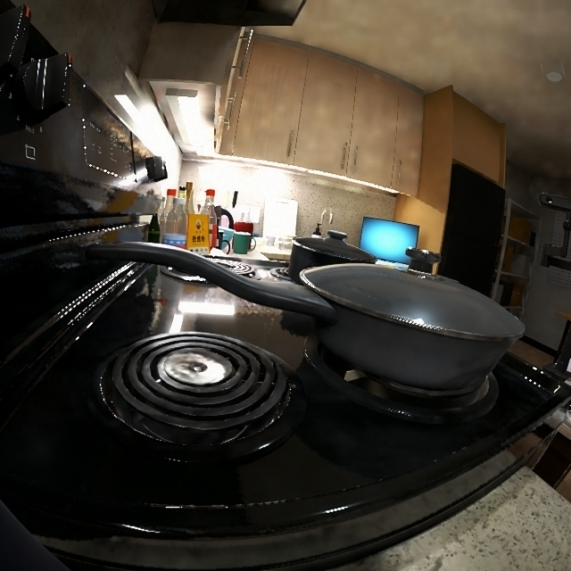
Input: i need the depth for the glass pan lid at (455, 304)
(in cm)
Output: 20.3
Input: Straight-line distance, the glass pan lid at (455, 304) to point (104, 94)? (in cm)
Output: 73.8
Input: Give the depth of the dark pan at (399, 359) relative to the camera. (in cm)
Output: 20.3
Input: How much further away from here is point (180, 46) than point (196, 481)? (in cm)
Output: 47.7
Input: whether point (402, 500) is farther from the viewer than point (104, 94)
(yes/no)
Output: No
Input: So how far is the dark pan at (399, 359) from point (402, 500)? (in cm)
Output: 11.6
